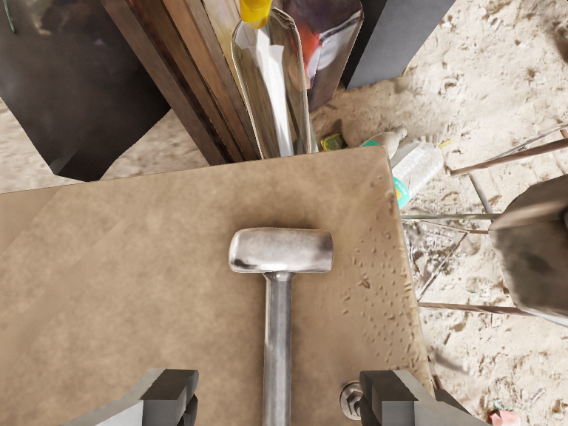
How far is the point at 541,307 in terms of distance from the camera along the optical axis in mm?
224

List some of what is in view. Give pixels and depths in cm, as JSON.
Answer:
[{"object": "steel hammer", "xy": [255, 243], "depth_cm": 17.6}, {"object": "stool", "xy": [503, 160], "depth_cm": 44.3}, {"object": "clear plastic water bottle", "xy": [410, 179], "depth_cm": 49.4}]

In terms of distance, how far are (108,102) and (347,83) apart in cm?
51.4

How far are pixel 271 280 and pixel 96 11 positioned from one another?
0.548 meters

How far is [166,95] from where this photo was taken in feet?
1.228

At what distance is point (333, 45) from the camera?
0.385 meters

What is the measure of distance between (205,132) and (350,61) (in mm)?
365

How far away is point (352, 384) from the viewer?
7.59 inches

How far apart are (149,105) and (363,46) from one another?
18.11 inches

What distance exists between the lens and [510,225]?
0.786ft

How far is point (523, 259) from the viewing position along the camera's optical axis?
232mm

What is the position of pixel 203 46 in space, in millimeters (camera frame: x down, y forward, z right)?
(-208, 300, -100)

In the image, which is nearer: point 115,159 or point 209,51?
point 209,51

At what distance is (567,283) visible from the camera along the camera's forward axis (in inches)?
7.83

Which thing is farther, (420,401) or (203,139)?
(203,139)

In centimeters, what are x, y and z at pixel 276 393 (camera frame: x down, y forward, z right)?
(12.6, 16.8, -0.5)

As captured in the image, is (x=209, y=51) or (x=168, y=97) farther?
(x=168, y=97)

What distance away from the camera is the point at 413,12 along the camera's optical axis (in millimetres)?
403
